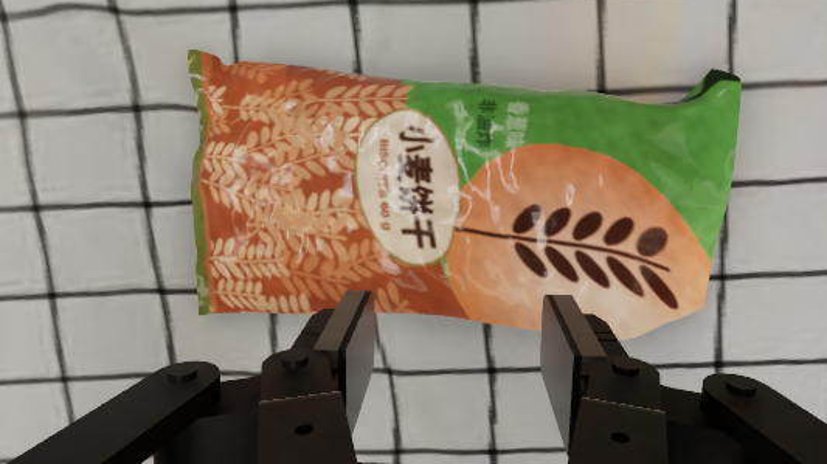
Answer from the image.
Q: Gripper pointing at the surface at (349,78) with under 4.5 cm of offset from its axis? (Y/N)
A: N.
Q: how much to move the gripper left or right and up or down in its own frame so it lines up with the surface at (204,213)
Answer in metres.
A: The gripper should go 0.098 m left and 0.012 m up.
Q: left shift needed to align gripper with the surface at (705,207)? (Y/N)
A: N.
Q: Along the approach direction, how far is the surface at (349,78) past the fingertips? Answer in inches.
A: About 3.2 in along the axis.
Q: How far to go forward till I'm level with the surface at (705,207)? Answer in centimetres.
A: Approximately 7.4 cm.
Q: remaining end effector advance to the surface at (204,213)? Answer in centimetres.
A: Approx. 8.2 cm.
